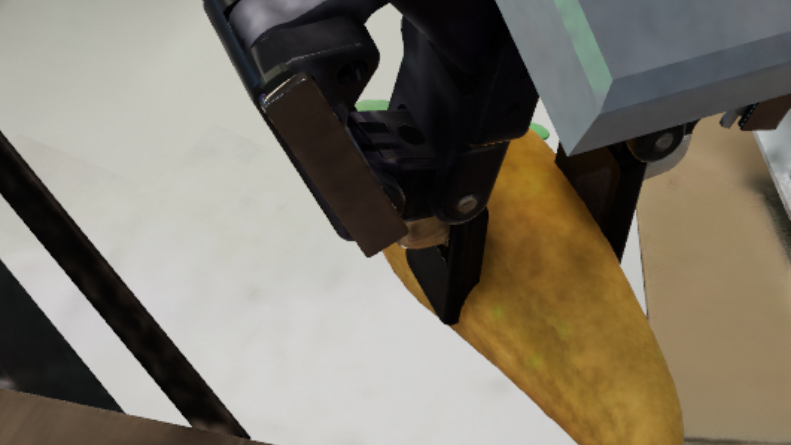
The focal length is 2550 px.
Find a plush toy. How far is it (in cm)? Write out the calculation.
Position in the image: (614, 374)
Opposite edges: (494, 365), (633, 290)
Apparent span = sqrt((633 - 494)**2 + (365 - 290)**2) = 158 px
Actual span ~ 3.2 cm
Distance from the camera = focal length * actual span / apparent span = 2550 * 3.2 / 158 = 51.6 cm
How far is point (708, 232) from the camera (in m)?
1.727
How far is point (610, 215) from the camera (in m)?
0.524
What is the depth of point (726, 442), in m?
1.540
